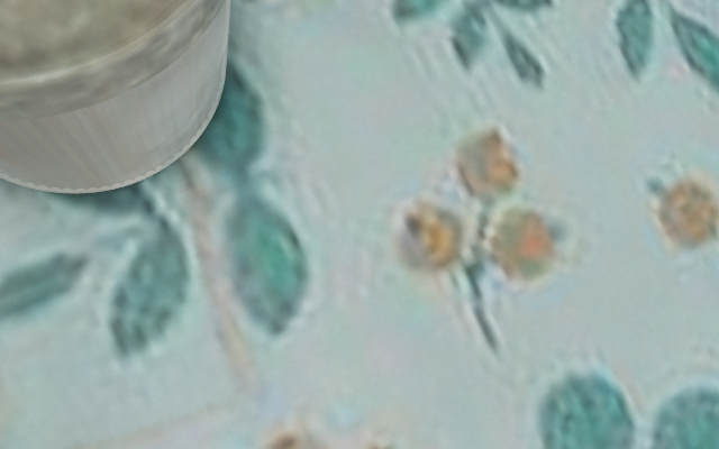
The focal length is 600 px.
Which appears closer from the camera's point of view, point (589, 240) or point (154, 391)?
point (154, 391)

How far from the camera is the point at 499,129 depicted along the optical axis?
18.5cm

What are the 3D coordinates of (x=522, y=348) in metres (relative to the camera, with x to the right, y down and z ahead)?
(0.048, 0.036, 0.174)

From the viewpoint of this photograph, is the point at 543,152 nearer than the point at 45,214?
No

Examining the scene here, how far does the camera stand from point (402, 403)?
0.535ft

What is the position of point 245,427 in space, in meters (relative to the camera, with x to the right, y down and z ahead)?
(-0.029, 0.052, 0.153)

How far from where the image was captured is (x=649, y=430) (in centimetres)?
17.9

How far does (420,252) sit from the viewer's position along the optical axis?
0.172 metres

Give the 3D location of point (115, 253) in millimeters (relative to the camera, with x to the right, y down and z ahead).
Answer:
(-62, 7, 153)

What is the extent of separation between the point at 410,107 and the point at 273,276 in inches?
2.56

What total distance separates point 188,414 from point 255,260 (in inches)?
1.66

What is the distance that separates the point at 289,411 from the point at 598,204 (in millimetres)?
113

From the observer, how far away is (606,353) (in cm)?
18.0

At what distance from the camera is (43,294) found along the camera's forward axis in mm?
147

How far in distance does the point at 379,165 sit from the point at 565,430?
9.4cm

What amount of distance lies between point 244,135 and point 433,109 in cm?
5.7

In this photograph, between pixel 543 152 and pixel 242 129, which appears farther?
pixel 543 152

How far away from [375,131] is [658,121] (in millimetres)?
98

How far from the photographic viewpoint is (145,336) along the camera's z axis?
15.1 cm

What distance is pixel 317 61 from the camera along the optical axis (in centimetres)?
17.4

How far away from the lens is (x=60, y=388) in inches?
5.69
